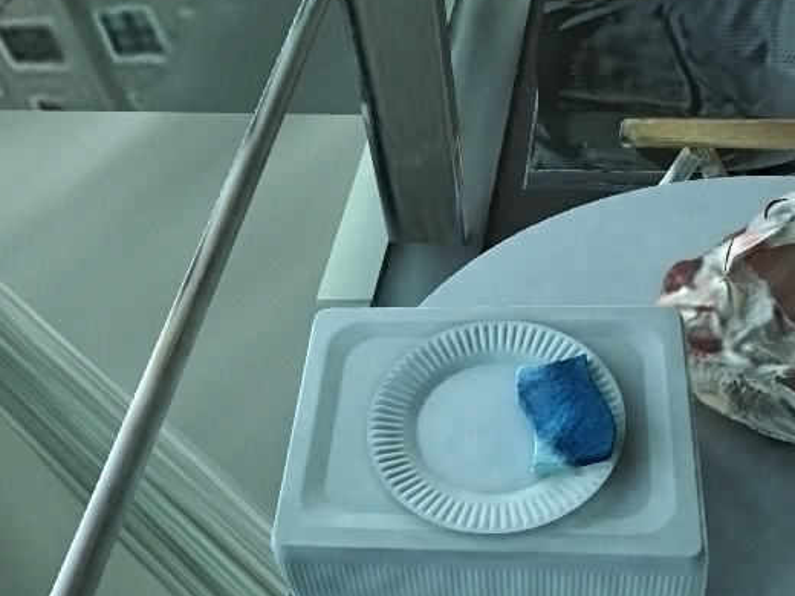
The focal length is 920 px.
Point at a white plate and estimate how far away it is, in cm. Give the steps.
Position in the image: (447, 388)
Opposite edges: (366, 427), (625, 427)
Apparent span = 625 − 366 = 259 px
Physical span ≈ 22.4 cm
Distance from the camera = focal length × physical span / apparent span = 920 × 22.4 / 259 = 79.6 cm
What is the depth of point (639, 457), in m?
0.782
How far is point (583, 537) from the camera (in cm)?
74.1
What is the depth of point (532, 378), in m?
0.818
